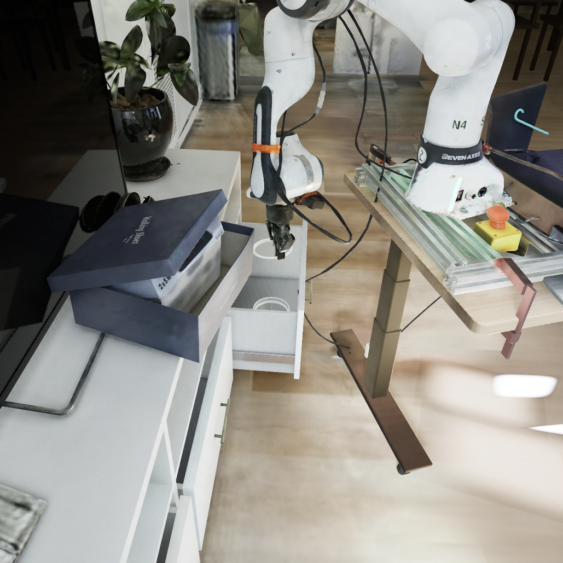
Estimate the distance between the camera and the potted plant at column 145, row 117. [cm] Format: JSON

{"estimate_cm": 141}

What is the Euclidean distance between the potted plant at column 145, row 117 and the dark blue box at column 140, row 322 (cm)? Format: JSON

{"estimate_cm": 70}

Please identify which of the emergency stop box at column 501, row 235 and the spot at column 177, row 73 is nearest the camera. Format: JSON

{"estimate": "emergency stop box at column 501, row 235"}

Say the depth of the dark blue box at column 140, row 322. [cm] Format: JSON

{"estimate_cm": 96}

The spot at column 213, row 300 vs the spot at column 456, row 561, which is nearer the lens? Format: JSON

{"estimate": "spot at column 213, row 300"}

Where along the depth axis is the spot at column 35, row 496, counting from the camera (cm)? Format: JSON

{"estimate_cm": 76}

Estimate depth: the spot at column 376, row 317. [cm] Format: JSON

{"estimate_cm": 147}

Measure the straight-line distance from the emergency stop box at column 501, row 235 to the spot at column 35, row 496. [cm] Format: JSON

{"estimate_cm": 94}

